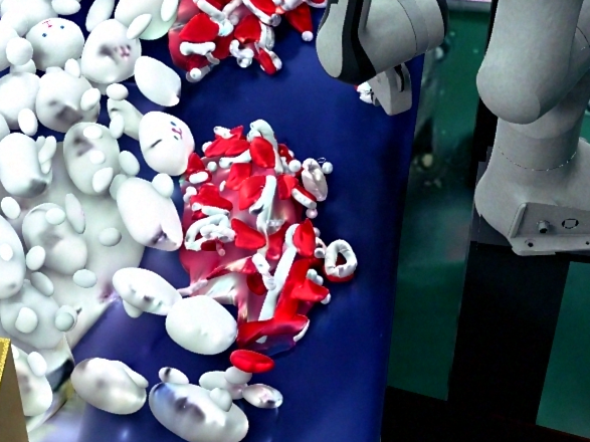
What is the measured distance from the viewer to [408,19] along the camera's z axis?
2660 mm

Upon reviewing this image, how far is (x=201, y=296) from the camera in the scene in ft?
8.806

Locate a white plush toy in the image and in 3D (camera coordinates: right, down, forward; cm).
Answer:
(215, 421), at (-10.0, 25.3, 256.5)

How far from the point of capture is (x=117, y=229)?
2.784 metres

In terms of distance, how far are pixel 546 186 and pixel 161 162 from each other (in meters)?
0.528

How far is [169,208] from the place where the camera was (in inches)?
108.87

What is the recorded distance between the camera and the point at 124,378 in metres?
2.585

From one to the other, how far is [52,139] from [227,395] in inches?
18.41

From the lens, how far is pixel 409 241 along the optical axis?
3655 millimetres

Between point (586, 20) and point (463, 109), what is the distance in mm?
1311

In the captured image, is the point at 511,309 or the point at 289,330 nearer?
the point at 289,330

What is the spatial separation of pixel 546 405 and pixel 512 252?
2.395 ft

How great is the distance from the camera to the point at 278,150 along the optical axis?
2.863 meters

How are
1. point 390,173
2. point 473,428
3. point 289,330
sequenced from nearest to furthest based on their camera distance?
1. point 289,330
2. point 390,173
3. point 473,428

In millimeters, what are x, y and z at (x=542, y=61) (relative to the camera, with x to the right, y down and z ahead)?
(300, -194, 2474)

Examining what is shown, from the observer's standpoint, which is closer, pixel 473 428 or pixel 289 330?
pixel 289 330

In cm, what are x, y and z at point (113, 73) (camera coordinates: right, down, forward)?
(-25.9, -21.0, 290.1)

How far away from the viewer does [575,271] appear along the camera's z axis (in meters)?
3.622
